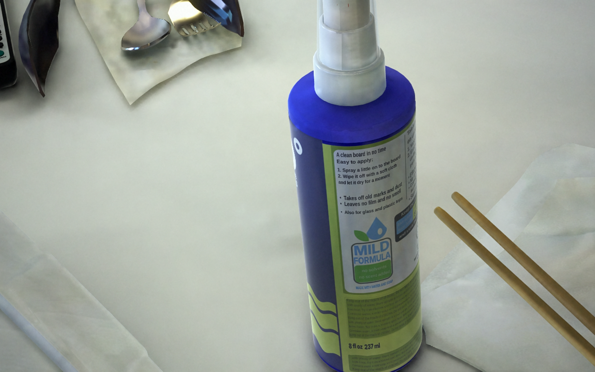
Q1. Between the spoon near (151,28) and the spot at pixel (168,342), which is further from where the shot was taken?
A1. Between the spoon near (151,28) and the spot at pixel (168,342), the one that lies farther from the camera is the spoon near (151,28).

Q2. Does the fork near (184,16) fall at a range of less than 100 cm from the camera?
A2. Yes

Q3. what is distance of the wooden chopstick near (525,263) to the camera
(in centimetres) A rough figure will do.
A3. Looking through the camera, the wooden chopstick near (525,263) is about 43 cm away.

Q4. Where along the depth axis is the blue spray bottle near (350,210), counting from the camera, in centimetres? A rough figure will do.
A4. The photo places the blue spray bottle near (350,210) at a depth of 44 cm.

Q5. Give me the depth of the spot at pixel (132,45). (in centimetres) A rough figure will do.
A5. From where the picture was taken, the spot at pixel (132,45) is about 75 cm away.

